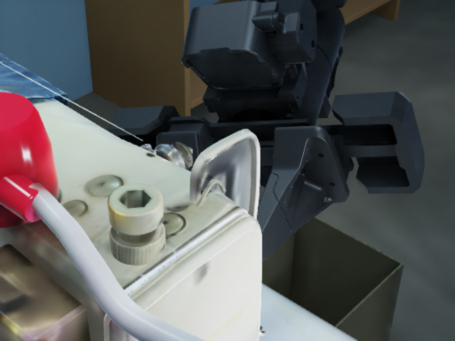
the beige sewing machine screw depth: 286 mm
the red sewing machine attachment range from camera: 279 mm
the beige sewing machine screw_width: 19 mm
